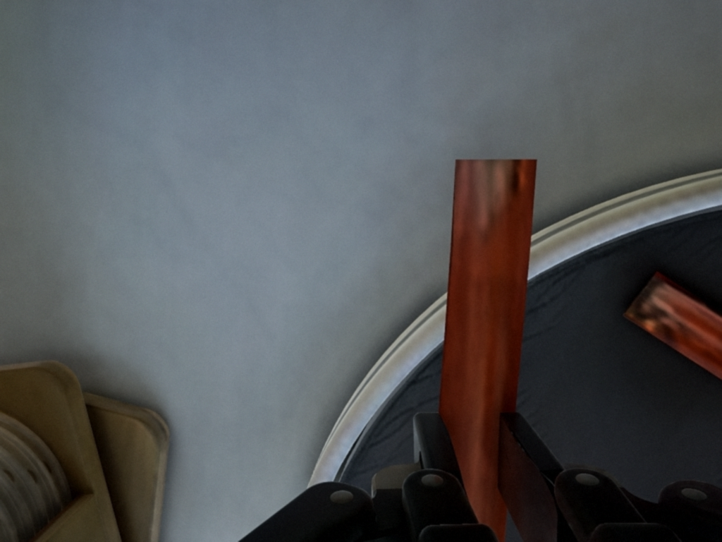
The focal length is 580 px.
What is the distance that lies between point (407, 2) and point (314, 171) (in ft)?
0.262

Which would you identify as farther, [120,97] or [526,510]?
[120,97]

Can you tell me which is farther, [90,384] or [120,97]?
[90,384]

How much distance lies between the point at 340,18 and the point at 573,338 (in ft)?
0.535

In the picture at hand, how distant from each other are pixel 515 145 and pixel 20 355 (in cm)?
26.7

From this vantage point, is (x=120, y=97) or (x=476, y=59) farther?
(x=120, y=97)

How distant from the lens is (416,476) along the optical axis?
0.388ft

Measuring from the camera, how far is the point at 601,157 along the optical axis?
0.241 m

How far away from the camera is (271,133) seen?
0.852ft

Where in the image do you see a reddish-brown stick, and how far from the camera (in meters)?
[694, 322], 0.222 meters

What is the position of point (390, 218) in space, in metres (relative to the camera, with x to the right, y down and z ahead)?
(0.013, -0.023, 0.259)

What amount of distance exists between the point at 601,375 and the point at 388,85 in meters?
0.148

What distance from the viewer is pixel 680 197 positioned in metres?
0.206

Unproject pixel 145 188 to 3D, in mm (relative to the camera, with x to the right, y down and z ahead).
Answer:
(-101, -39, 274)

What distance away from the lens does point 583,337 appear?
0.767 ft

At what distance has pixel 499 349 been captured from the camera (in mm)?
155

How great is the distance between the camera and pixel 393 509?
0.378 ft

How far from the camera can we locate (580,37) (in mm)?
233
